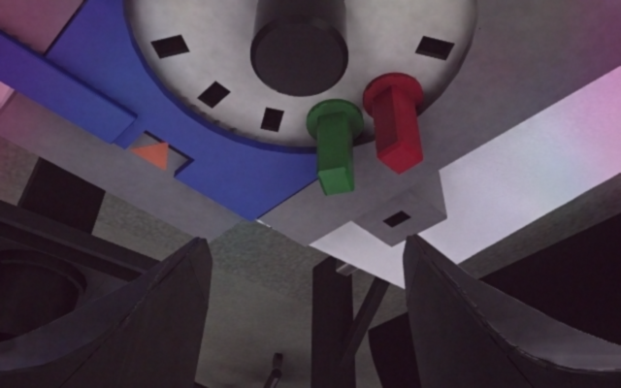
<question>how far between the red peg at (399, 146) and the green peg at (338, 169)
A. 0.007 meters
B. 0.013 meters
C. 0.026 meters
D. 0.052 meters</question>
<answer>C</answer>
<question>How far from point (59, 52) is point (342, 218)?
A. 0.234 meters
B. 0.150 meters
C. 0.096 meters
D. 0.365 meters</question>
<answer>B</answer>
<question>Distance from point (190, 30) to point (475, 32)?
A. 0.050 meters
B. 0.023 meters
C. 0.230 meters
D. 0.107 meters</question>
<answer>D</answer>
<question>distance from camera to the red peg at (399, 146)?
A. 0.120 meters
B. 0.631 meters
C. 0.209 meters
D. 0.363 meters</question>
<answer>C</answer>
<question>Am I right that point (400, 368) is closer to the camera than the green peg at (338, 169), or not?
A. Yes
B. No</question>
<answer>B</answer>
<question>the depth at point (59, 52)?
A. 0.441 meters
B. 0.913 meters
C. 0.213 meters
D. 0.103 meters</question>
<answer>C</answer>
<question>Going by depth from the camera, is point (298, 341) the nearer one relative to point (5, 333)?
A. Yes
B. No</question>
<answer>B</answer>
